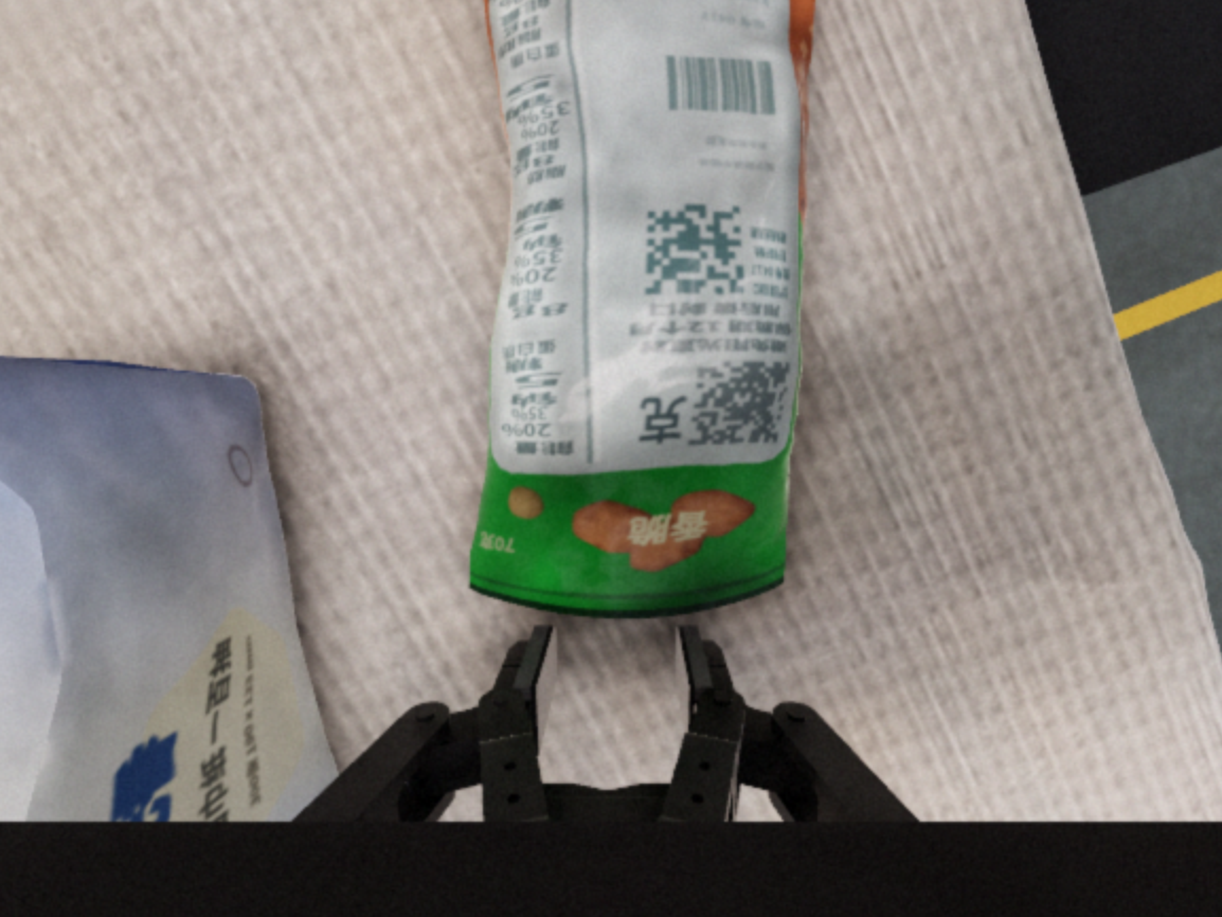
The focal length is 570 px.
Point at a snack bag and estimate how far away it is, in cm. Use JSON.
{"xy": [680, 488], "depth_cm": 16.5}
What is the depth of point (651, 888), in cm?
3.3
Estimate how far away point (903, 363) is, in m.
0.190
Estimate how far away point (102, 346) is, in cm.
18.5
